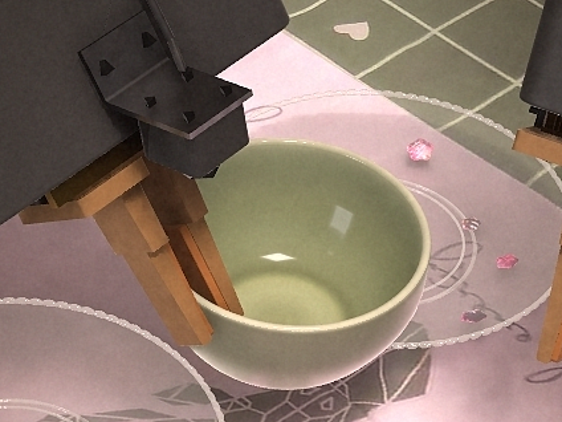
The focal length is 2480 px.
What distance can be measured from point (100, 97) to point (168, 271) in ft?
0.213

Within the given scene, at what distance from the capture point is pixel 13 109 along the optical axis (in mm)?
717

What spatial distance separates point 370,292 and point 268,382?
0.197 feet

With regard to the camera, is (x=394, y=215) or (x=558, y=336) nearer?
(x=558, y=336)

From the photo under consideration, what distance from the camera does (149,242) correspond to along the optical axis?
0.759 metres

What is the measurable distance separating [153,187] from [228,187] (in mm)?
71

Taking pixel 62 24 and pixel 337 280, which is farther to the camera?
pixel 337 280

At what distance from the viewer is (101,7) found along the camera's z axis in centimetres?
73.8

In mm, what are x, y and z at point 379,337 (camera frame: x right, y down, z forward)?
(31, 40, 788)

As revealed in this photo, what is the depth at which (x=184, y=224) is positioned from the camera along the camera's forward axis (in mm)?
774

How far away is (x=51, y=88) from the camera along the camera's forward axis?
2.381 ft

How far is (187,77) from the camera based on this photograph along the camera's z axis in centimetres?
73.6

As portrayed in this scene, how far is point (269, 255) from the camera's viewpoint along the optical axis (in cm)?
85.2

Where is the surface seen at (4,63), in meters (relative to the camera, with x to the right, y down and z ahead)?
(-0.080, -0.043, 0.716)

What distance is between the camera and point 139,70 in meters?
0.742

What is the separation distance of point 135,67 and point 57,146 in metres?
0.036

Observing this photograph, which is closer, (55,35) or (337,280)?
(55,35)

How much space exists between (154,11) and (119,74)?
0.023 meters

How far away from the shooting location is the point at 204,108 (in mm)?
723

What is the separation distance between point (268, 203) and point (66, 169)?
0.136m

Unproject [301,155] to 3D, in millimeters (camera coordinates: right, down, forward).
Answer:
(7, -19, 841)
